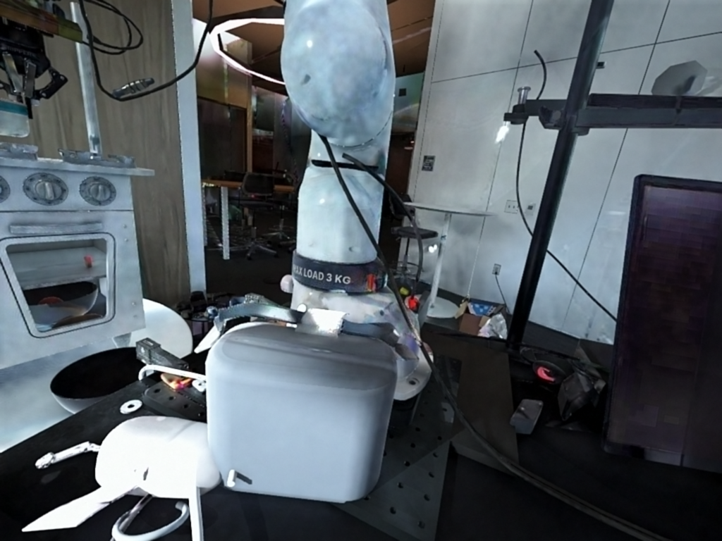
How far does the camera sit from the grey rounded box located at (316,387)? 233 millimetres or so.
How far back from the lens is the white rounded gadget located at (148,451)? It's roughly 260 millimetres from the lens.
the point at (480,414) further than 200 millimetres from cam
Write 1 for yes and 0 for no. 1
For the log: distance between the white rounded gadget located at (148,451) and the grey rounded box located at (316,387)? Approximately 168 millimetres.
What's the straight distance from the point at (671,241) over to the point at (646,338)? Just about 117 millimetres.
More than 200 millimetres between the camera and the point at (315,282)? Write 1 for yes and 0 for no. 1
